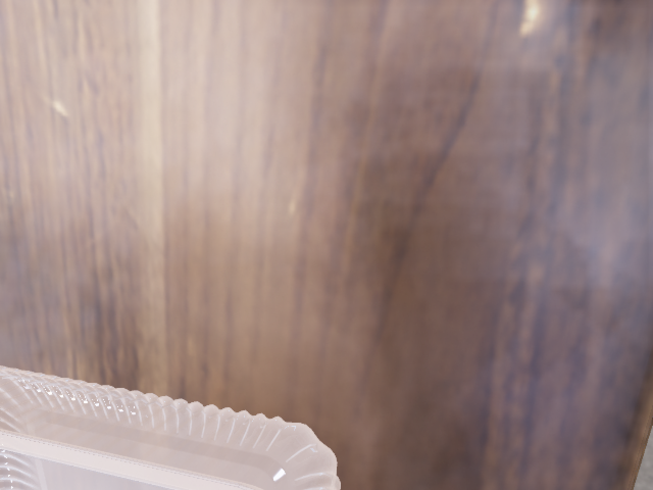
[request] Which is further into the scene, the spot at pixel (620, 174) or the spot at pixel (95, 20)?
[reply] The farther one is the spot at pixel (95, 20).
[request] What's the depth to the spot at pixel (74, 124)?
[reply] Its depth is about 6.2 in.
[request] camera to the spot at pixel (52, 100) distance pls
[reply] Estimated at 6.2 in.
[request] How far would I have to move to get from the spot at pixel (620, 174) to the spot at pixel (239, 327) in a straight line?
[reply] It comes to 3.5 in.
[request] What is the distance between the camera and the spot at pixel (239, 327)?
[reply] 6.3 in, roughly.
